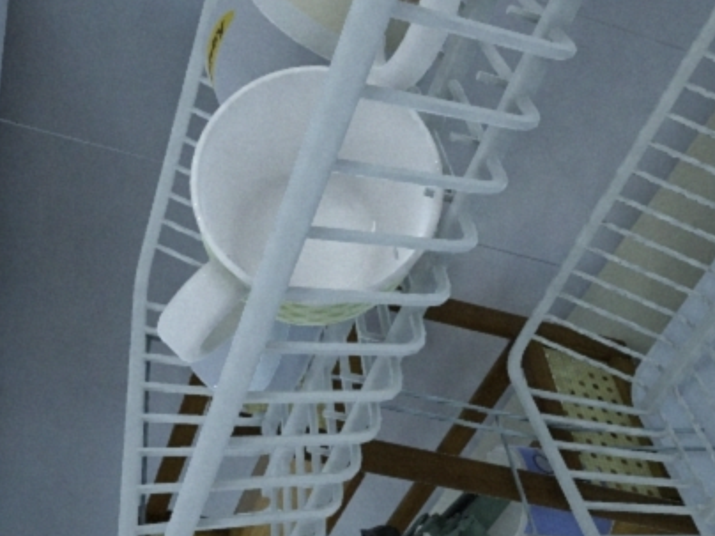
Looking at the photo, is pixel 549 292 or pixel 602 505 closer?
pixel 602 505

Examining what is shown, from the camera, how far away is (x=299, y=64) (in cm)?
36.7

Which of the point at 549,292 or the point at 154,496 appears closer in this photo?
the point at 549,292

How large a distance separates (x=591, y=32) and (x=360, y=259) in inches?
17.36

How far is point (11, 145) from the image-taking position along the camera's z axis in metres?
0.716

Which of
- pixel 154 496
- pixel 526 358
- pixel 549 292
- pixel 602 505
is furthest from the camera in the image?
pixel 154 496

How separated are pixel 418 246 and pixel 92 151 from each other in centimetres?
55.0

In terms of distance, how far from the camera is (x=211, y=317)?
0.877 feet

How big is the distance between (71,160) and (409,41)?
53.3 cm

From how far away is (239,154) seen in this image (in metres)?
0.319

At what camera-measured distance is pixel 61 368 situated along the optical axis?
892 millimetres

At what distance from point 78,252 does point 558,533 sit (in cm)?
50.0

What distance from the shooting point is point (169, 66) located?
0.681m

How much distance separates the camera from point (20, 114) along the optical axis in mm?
698

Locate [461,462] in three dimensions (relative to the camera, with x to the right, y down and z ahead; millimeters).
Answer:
(72, 136, 587)

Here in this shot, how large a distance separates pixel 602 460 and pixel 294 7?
48.0cm

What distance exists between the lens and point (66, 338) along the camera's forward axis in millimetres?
864

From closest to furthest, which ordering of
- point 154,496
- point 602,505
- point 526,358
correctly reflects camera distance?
point 602,505 → point 526,358 → point 154,496

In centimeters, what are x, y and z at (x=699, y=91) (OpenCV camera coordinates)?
(21.7, -11.3, 55.0)

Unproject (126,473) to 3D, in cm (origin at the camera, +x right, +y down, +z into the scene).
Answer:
(-12.7, 11.2, 44.6)

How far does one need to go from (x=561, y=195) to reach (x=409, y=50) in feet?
1.794

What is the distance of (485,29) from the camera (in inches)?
8.24
